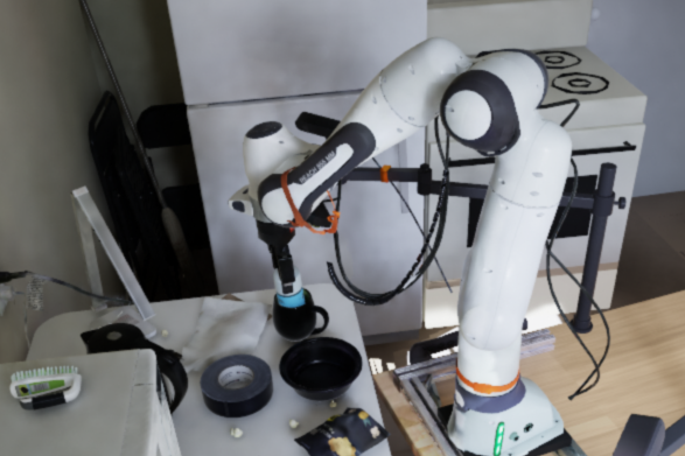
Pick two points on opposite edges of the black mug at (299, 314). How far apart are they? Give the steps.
Real size ≈ 12.7 cm
Endpoints: (273, 320), (325, 309)
Apparent size = √((325 - 273)² + (320 - 309)²) = 53 px
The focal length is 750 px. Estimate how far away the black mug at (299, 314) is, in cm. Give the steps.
Depth = focal length × real size / apparent size = 750 × 12.7 / 53 = 179.7 cm
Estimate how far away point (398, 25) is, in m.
2.209
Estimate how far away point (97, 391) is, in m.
1.217
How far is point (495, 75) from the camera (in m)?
1.017
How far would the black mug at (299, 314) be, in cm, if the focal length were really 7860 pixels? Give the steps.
Depth = focal length × real size / apparent size = 7860 × 12.7 / 53 = 1883.4 cm
